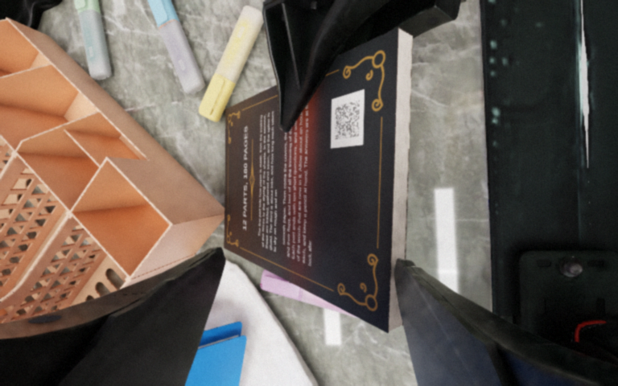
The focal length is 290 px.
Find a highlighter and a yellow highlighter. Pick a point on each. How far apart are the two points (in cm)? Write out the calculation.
Highlighter: at (175, 47), depth ≈ 30.3 cm
Yellow highlighter: at (245, 22), depth ≈ 28.5 cm
Difference in the image plane ≈ 7.9 cm
Depth difference = 30.3 - 28.5 = 1.8 cm
Total distance = sqrt(difference in the image plane^2 + depth difference^2) = sqrt(7.9^2 + 1.8^2) = 8.1 cm
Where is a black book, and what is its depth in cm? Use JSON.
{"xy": [320, 203], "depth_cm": 18.0}
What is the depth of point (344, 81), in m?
0.162
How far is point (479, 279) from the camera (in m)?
0.262
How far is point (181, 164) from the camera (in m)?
0.325
